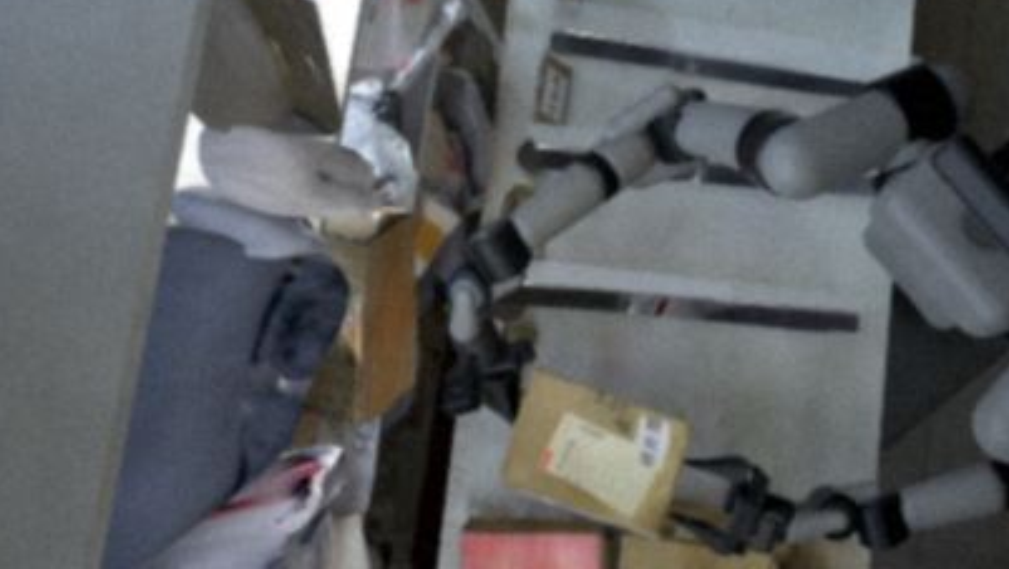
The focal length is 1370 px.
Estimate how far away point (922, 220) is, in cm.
142.3
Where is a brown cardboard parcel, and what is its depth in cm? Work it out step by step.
Location: (547, 459)
Opposite edges: (513, 425), (679, 480)
Apparent size = √((679 − 513)² + (480 − 425)²) = 175 px
Actual size ≈ 21.0 cm
Distance from the camera = focal length × actual size ÷ apparent size = 1370 × 21.0 ÷ 175 = 164.4 cm
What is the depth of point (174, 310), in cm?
133.9
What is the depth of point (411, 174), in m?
1.72
